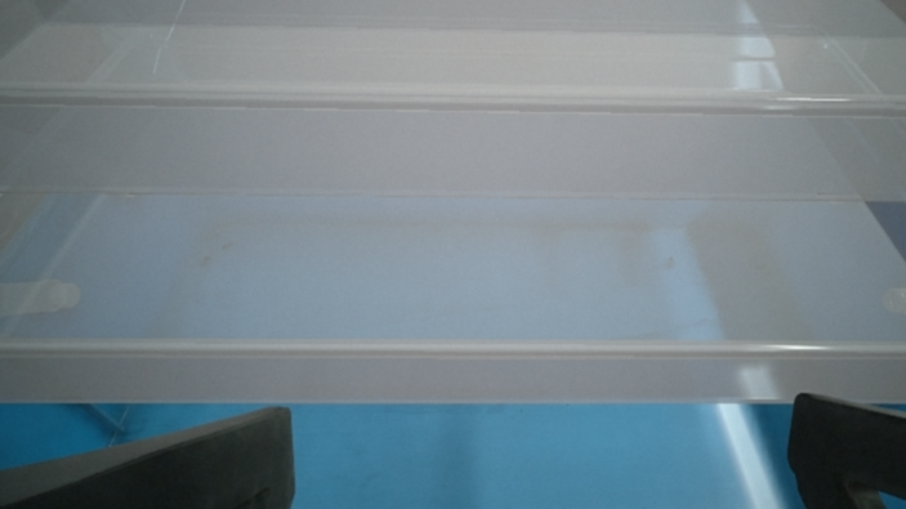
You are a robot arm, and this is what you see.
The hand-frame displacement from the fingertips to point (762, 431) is 8.5 centimeters right, 5.2 centimeters down and 9.1 centimeters forward.
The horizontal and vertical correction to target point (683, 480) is 5.4 centimeters right and 6.1 centimeters down.
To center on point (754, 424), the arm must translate right.
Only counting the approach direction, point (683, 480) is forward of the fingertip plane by 7.8 centimeters.
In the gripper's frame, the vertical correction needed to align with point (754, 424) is 5.1 centimeters down.
